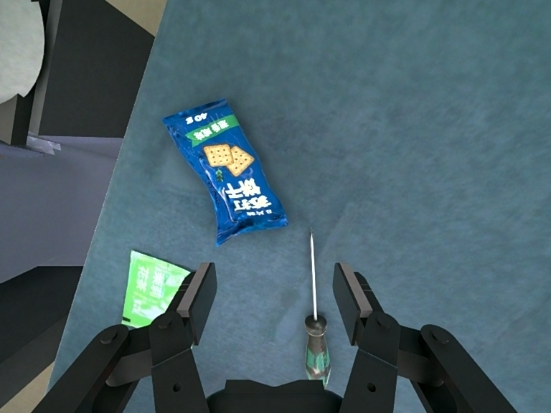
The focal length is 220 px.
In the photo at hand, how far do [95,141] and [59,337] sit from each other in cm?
38.5

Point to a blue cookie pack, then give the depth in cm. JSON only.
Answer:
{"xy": [214, 155], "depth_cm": 17.4}

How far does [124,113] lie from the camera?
0.993ft

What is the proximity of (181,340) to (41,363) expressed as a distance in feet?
1.925

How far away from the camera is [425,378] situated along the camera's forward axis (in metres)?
0.085

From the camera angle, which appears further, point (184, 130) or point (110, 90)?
point (110, 90)

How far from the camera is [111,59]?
24.7 centimetres

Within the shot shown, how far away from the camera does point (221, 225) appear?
19.1cm

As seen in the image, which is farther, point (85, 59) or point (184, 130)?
point (85, 59)

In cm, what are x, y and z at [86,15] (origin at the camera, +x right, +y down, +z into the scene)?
(-17.2, -17.4, 20.4)

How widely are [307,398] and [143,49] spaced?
37.3cm

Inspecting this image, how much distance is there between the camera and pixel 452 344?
0.266 ft

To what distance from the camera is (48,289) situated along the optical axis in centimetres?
44.2

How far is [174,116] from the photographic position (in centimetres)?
18.0

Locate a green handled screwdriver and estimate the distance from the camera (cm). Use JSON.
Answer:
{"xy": [315, 361], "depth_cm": 22.7}

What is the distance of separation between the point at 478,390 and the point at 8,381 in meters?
0.619

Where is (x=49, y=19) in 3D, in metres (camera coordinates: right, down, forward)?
(-0.190, -0.158, 0.189)

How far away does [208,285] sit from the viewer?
12.0 cm

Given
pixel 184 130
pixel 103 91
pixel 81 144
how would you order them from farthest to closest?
pixel 81 144 → pixel 103 91 → pixel 184 130
